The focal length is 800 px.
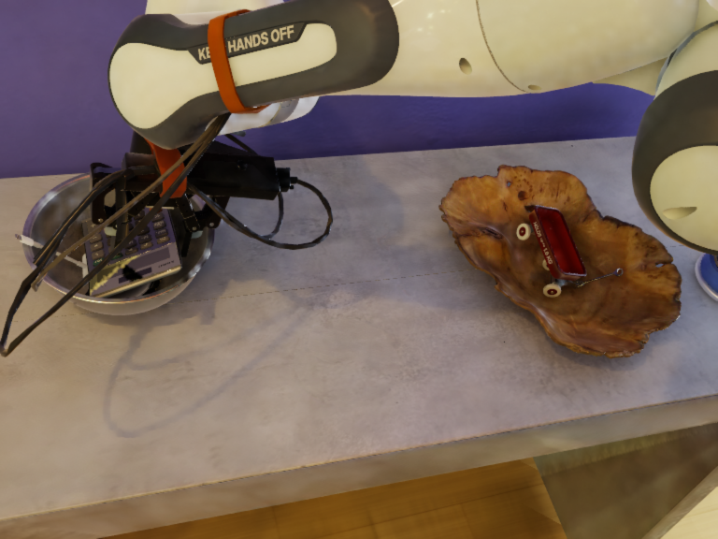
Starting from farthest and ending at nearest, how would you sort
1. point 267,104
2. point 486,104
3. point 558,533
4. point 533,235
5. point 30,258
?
1. point 558,533
2. point 486,104
3. point 533,235
4. point 30,258
5. point 267,104

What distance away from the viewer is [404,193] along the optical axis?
1075 millimetres

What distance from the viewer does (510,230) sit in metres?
1.03

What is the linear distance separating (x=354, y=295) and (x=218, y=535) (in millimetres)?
782

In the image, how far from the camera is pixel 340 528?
5.097 ft

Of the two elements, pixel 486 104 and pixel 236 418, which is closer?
pixel 236 418

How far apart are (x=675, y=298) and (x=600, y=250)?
0.12 meters

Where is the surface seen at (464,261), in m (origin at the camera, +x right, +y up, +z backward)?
(0.133, 0.010, -1.009)

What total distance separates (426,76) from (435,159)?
0.64 metres

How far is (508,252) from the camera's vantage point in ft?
3.25

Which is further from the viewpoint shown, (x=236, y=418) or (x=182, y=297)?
(x=182, y=297)

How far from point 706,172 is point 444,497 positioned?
4.394ft

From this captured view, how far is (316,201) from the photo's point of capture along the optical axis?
3.413ft

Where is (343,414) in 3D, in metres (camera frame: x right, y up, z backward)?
(-0.016, -0.152, -0.842)

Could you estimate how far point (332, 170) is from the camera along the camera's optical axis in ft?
3.55

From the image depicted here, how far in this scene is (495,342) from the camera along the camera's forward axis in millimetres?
932

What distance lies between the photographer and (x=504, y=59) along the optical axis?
18.38 inches
